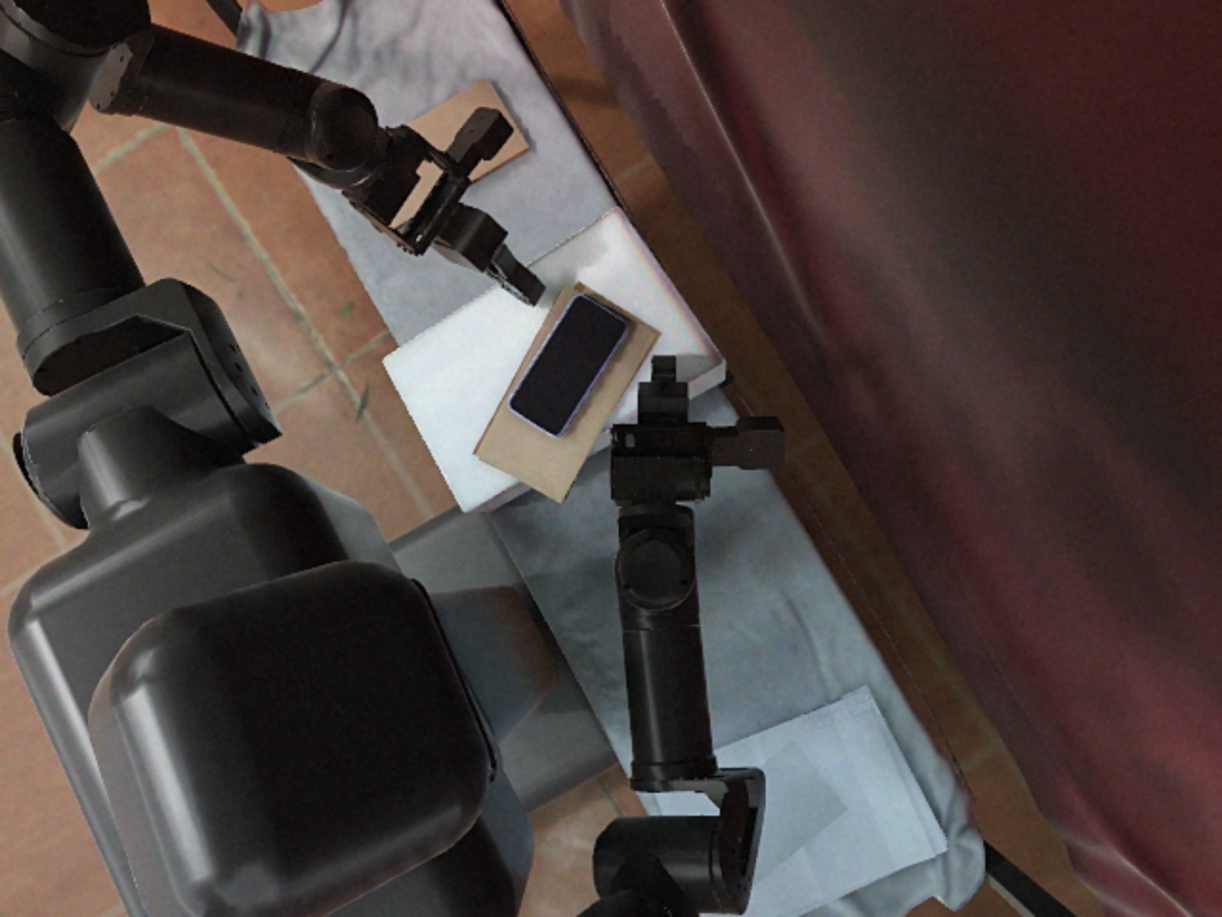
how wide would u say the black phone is approximately 7.7 cm
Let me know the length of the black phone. approximately 16.3 cm
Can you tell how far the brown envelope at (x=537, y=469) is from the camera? approximately 115.7 cm
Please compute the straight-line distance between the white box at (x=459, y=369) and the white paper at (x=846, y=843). approximately 76.0 cm
